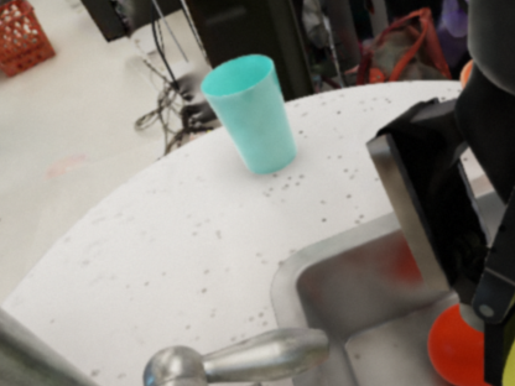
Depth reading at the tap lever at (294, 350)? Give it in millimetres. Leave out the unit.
205
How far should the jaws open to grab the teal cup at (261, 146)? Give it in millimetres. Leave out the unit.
42
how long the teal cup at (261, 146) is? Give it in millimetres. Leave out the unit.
78
